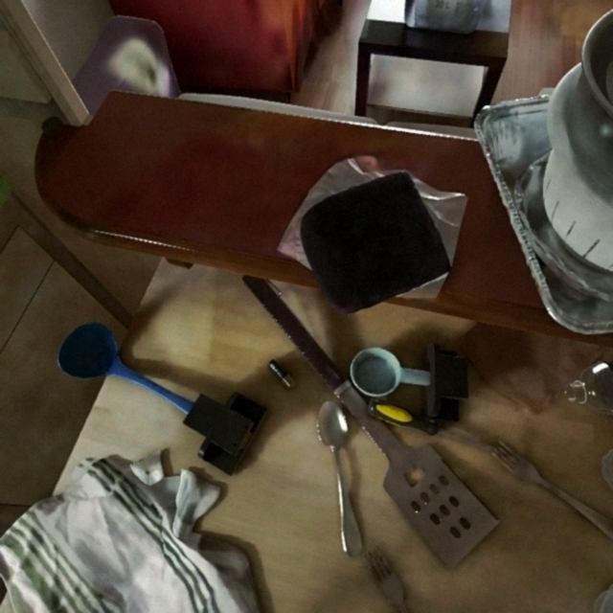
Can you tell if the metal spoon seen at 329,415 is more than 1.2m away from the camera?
No
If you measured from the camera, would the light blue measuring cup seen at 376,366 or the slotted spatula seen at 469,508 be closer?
The slotted spatula
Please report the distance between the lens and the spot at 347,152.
Approximately 0.646m
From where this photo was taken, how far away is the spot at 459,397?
Approximately 0.597m
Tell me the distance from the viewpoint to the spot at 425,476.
Approximately 0.591m
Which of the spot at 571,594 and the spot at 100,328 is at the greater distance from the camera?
The spot at 100,328
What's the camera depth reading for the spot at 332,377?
Approximately 0.645m
